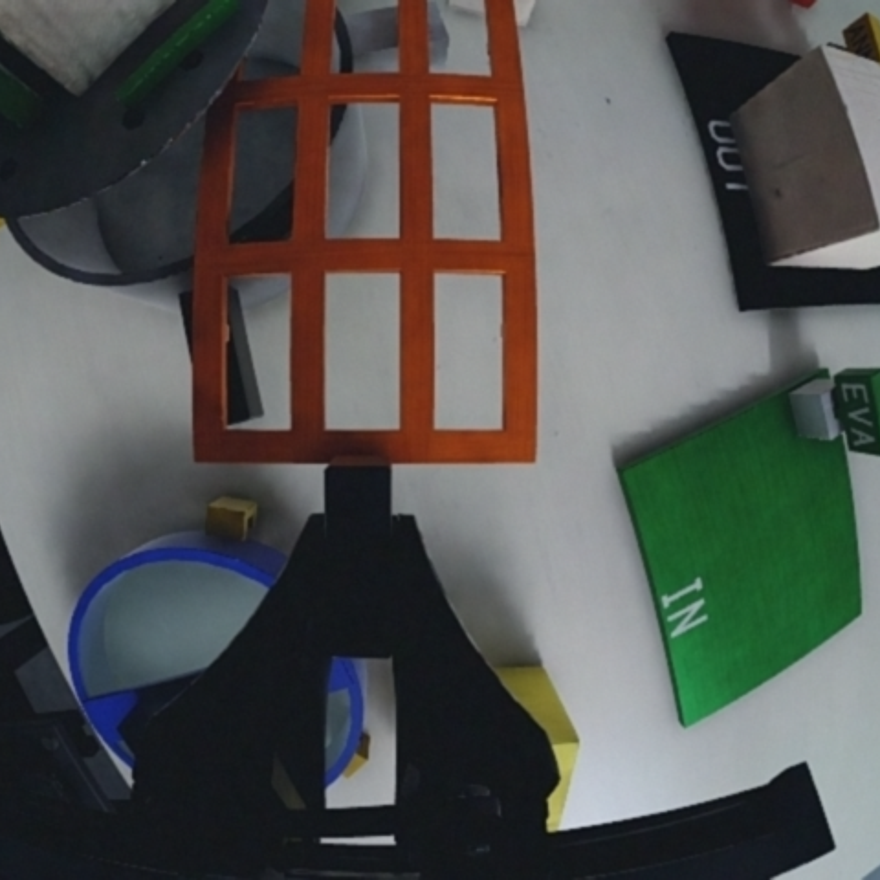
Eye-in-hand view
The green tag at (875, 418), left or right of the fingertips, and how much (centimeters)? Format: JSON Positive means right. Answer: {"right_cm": 20.5}
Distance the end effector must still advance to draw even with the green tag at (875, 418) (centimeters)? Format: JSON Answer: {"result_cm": 4.2}
